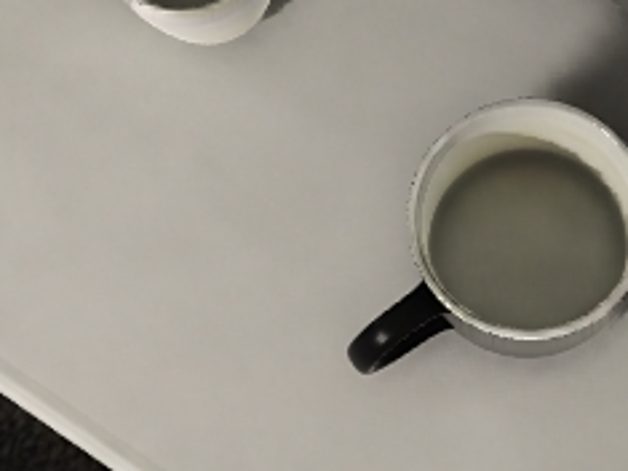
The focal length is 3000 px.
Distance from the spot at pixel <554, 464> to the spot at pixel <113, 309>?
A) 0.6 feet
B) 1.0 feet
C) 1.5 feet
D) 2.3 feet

A

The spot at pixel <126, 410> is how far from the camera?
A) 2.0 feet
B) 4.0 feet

B

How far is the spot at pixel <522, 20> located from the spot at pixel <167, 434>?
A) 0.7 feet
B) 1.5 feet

A

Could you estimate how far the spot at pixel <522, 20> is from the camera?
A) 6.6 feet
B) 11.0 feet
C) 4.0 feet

C

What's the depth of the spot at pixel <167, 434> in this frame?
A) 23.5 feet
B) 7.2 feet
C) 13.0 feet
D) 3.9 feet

D

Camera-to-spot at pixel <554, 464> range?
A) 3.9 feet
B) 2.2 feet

A

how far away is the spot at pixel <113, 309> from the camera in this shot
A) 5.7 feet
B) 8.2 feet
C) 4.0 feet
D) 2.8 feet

C

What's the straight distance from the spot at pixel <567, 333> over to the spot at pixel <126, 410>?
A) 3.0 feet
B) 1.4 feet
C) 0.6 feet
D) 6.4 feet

C

